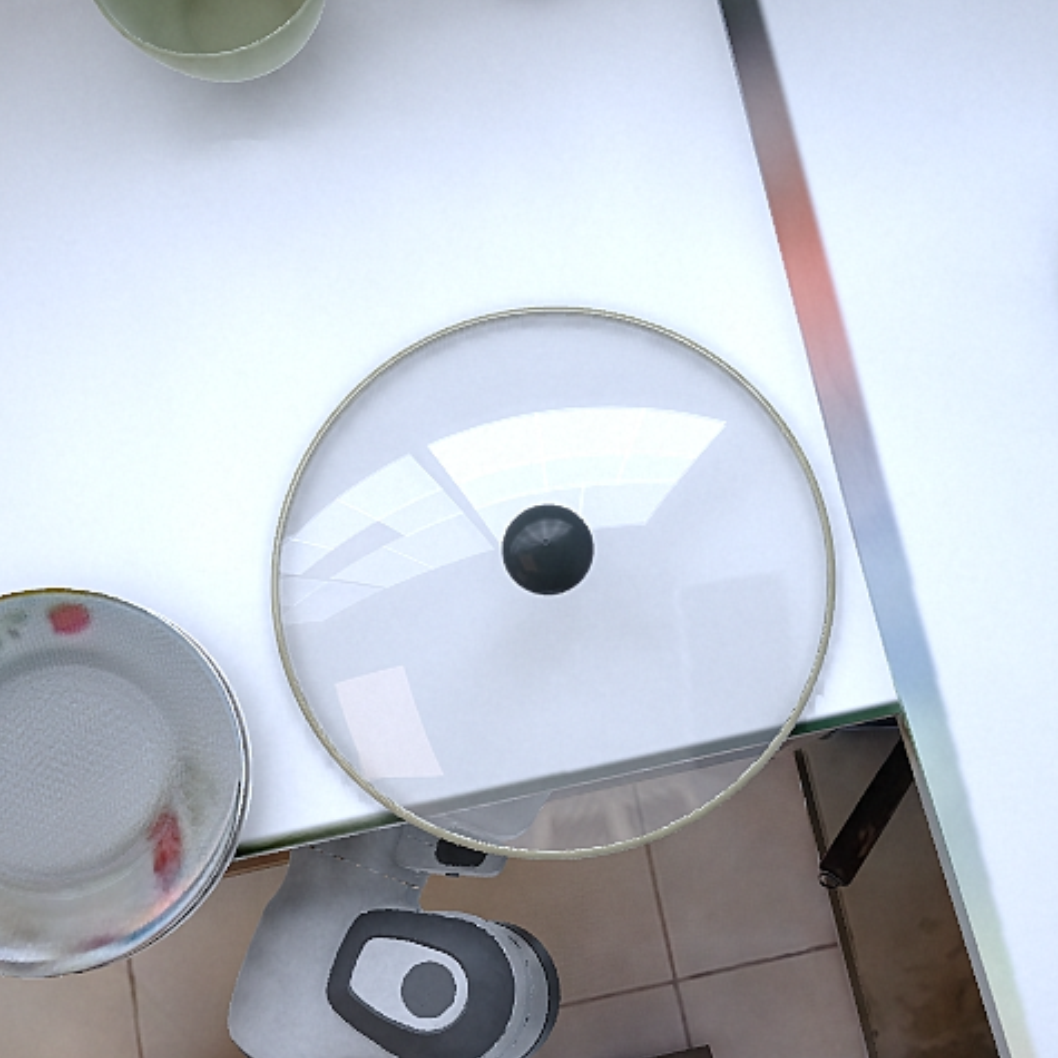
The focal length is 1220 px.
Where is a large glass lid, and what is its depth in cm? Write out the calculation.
Location: (459, 644)
Edge pixels: (272, 583), (834, 583)
Apparent size = 834 − 272 = 562 px
True size ≈ 31.7 cm
Distance from the camera = focal length × true size ÷ apparent size = 1220 × 31.7 ÷ 562 = 68.8 cm
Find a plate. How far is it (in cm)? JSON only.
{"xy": [25, 836], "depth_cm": 65.7}
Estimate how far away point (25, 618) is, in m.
0.658
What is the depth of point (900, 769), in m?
1.097
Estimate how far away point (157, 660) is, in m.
0.661
